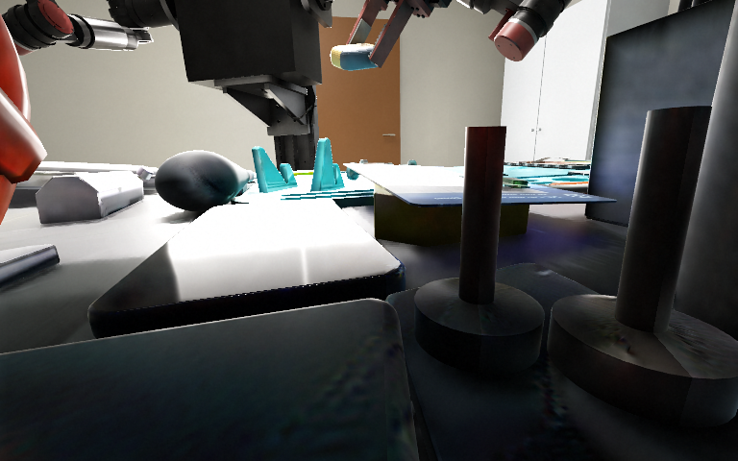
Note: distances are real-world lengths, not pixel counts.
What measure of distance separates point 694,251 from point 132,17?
1168 mm

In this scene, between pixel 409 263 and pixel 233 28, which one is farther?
pixel 233 28

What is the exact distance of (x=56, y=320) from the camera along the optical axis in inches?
3.06

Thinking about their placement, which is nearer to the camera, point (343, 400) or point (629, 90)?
point (343, 400)

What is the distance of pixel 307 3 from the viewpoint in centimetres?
66.9

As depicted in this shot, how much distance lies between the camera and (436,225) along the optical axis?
12.4 centimetres

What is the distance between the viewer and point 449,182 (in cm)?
16.2

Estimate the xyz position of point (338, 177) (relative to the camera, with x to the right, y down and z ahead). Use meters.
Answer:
(-0.028, -0.049, 0.287)

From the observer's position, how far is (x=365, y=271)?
0.267 ft

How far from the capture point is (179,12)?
735 mm

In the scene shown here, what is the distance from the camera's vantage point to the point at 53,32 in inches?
23.13

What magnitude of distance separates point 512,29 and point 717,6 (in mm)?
502

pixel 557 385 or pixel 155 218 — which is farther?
pixel 155 218

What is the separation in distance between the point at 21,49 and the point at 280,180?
0.726m

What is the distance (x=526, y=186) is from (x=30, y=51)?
93.5 cm

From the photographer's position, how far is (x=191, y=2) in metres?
0.721

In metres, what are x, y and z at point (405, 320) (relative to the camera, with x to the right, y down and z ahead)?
(0.008, 0.018, 0.064)
